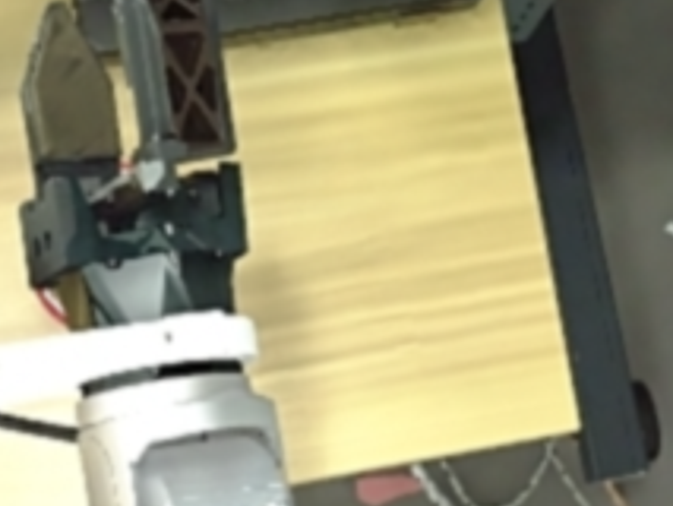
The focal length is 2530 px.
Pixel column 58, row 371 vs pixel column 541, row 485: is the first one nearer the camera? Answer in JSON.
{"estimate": true}
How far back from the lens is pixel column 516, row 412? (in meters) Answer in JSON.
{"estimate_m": 1.23}
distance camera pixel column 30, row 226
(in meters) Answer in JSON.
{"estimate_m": 0.77}
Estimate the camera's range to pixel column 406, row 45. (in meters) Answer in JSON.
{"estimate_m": 1.25}
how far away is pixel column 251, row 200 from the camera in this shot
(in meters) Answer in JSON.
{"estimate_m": 1.23}
